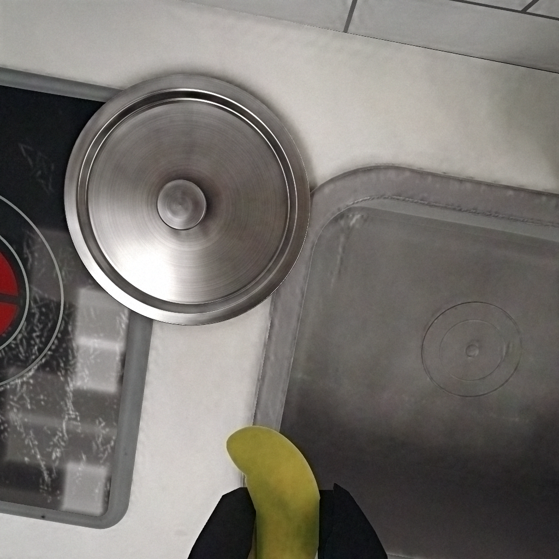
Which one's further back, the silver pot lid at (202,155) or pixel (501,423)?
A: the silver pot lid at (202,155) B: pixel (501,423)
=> B: pixel (501,423)
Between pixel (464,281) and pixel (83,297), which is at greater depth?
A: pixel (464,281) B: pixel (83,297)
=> A: pixel (464,281)
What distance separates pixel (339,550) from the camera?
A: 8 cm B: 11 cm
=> B: 11 cm
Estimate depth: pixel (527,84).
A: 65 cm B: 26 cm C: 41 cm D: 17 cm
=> D: 17 cm
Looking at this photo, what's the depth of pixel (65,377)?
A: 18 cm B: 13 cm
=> A: 18 cm
